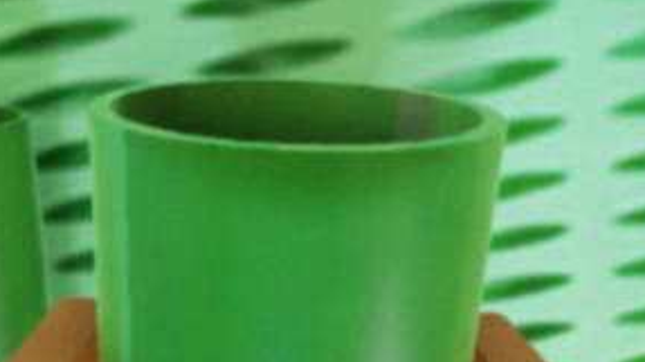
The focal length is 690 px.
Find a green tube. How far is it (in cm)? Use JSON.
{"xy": [306, 291], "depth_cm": 4.0}
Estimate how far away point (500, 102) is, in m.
0.137
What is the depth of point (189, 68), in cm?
13.8
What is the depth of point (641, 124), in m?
0.138
